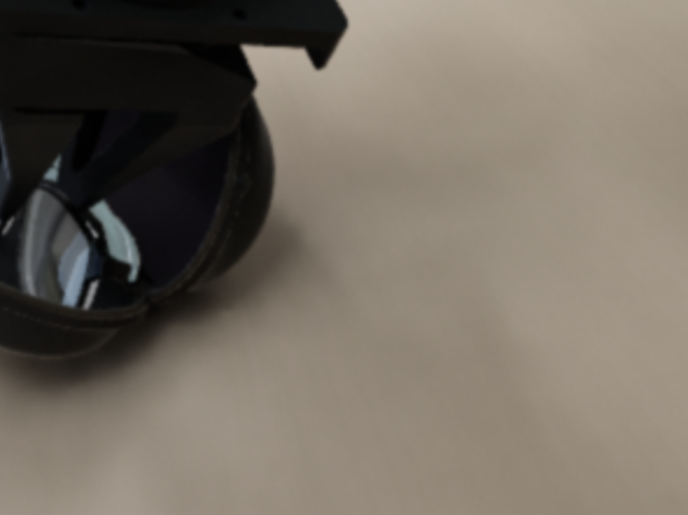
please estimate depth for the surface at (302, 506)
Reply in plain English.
It's roughly 253 mm from the lens.
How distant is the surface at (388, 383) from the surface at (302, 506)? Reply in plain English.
Just about 42 mm.
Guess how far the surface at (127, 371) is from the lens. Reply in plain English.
Depth: 312 mm.
